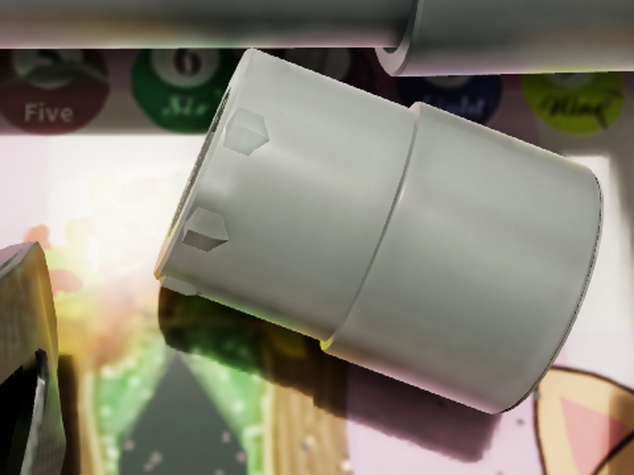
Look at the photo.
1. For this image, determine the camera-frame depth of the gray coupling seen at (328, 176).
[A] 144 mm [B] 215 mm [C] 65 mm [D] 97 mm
[D]
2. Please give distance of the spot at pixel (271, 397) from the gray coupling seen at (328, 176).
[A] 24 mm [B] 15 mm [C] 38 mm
[C]
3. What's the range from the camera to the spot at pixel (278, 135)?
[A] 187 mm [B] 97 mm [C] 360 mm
[B]
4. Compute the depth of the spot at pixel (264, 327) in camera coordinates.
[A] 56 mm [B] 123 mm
[B]
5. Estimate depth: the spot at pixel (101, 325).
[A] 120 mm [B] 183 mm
[A]
